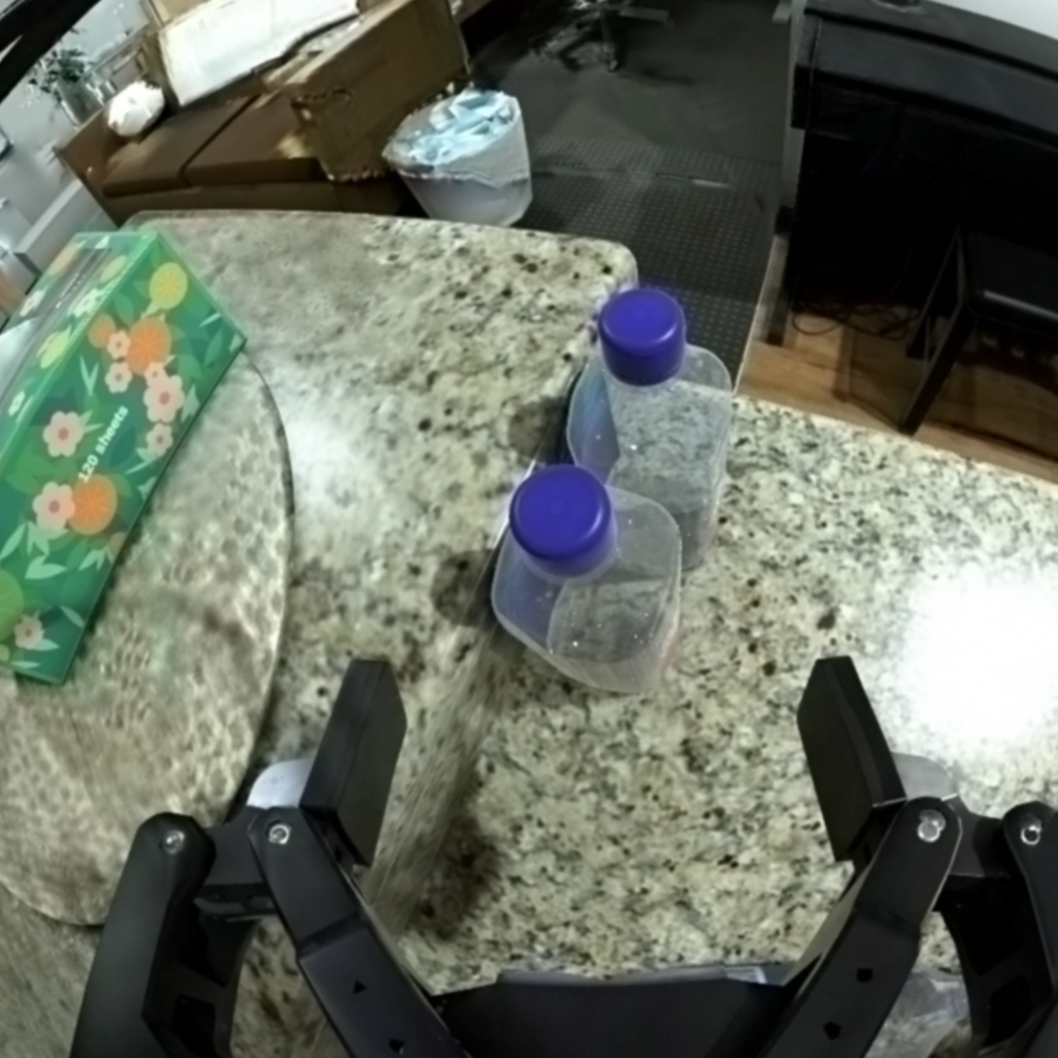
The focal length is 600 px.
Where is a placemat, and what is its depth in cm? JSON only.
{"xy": [196, 568], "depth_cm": 24.0}
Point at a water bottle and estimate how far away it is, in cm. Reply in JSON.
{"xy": [639, 613], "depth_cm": 19.0}
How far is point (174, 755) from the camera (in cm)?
19.6
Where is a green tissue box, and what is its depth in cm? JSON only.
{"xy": [108, 427], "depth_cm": 23.2}
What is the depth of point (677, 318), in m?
0.191
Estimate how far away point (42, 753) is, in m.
0.199
